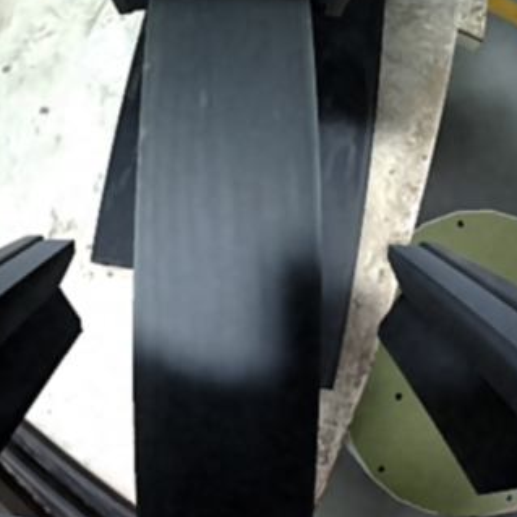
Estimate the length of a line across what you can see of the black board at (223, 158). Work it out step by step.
True size ≈ 4.8 cm
Opposite edges: (138, 158), (319, 158)
Size in pixels = 319 − 138 = 181 px
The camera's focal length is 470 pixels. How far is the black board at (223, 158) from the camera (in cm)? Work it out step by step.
Distance from the camera = focal length × true size / size in pixels = 470 × 4.8 / 181 = 12.5 cm
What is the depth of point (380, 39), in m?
0.26
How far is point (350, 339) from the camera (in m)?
0.27
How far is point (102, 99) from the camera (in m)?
0.28
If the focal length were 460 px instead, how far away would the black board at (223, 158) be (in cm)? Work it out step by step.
Distance from the camera = focal length × true size / size in pixels = 460 × 4.8 / 181 = 12.2 cm
